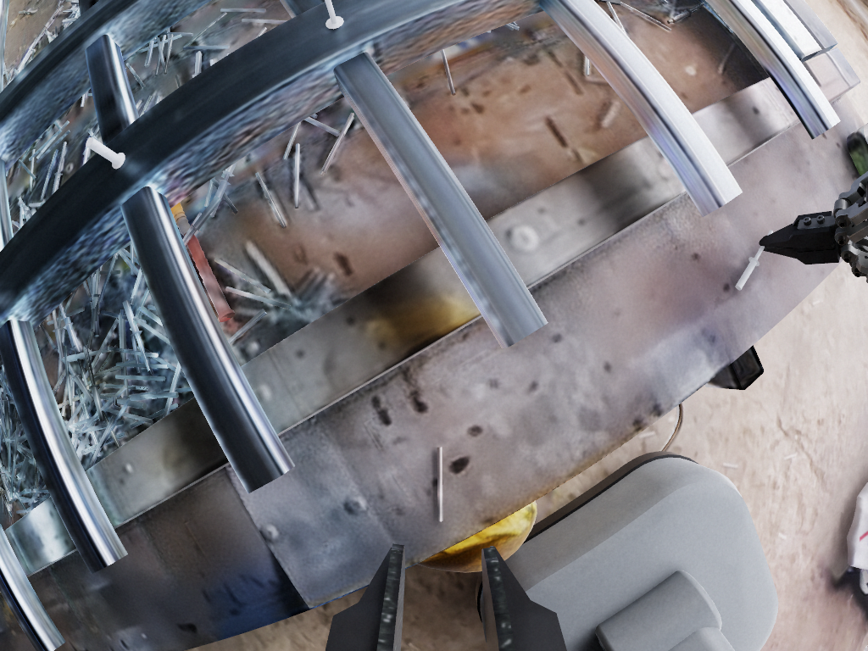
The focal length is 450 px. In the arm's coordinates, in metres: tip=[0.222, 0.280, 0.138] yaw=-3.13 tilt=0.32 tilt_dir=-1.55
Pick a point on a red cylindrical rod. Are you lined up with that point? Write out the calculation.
Red cylindrical rod: at (213, 291)
Going straight down, the gripper lands at: (439, 460)
Gap right in the picture ≈ -0.134 m
Gap up in the picture ≈ 0.097 m
Picture right, in the arm's axes = (cos(yaw), sin(yaw)) = (cos(-3.13), sin(-3.13)) = (-1.000, -0.012)
Picture up, in the arm's axes = (-sin(yaw), cos(yaw)) = (0.012, -1.000)
Move = gap right × picture right + gap up × picture up = -0.134 × (-1.000, -0.012) + 0.097 × (0.012, -1.000) = (0.135, -0.095) m
Goal = tip + move = (0.222, 0.280) + (0.135, -0.095) = (0.357, 0.185) m
Distance to move = √(0.135² + (-0.095)²) = 0.165 m
Lined up (within 0.02 m)? 0.165 ≥ 0.02, so no
